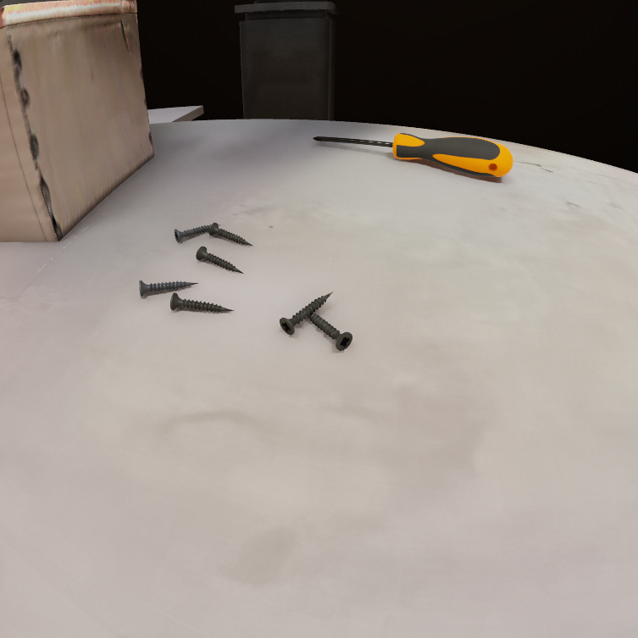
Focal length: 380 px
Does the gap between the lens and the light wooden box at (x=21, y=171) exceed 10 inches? No
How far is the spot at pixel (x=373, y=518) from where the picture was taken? 3.6 inches
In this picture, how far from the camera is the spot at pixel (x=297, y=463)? 4.1 inches
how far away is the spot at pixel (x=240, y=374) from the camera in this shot 5.0 inches
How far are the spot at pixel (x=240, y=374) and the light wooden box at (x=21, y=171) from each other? 7.0 inches
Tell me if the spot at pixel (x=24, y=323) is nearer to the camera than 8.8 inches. Yes
